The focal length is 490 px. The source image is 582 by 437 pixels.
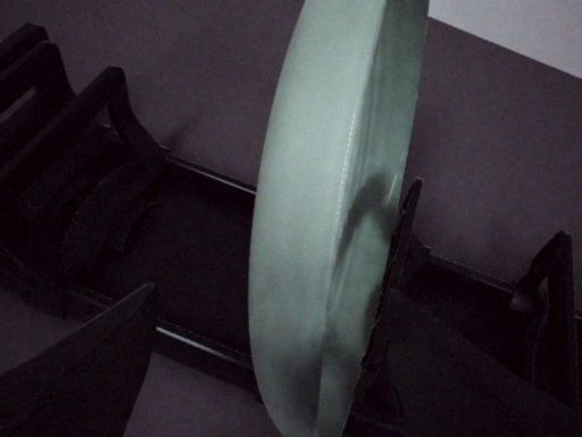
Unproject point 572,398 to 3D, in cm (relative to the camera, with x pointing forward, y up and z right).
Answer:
(18.5, -6.8, 10.6)

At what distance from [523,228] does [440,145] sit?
8.6 centimetres

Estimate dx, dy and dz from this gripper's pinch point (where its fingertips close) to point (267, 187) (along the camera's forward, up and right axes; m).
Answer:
(-0.019, 0.031, -0.002)

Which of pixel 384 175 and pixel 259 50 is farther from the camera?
pixel 259 50

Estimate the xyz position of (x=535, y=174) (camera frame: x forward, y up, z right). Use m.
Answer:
(0.370, 0.033, 0.185)

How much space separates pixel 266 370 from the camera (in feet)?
0.396

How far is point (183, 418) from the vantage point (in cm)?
23.1

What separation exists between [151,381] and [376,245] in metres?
0.139

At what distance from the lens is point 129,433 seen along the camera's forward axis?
224mm

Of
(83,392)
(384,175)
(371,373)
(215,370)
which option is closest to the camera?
(83,392)

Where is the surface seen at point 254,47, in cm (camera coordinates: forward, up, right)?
(40.8, 14.2, -3.1)

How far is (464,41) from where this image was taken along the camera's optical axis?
464mm

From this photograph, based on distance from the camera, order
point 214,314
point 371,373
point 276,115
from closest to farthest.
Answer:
point 276,115, point 371,373, point 214,314

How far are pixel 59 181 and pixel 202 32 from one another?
19.5cm

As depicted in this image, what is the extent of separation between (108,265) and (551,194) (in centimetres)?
30.9

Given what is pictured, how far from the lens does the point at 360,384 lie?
0.198m

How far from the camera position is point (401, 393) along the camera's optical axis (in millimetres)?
112

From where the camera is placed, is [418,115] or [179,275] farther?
[418,115]

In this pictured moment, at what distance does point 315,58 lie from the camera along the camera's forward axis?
0.338 feet

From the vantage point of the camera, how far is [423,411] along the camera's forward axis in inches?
4.04

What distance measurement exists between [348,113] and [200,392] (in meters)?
0.187

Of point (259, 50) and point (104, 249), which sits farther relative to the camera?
point (259, 50)

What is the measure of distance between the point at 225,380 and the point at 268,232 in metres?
0.156

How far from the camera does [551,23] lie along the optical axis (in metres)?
0.441

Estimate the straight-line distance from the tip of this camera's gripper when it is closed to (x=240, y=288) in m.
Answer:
0.144

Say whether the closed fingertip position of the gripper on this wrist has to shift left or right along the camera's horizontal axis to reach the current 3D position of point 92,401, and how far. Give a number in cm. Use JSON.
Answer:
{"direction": "left", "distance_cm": 3.2}

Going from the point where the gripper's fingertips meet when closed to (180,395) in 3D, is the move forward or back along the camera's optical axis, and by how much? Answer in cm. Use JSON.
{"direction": "forward", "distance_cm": 11.0}
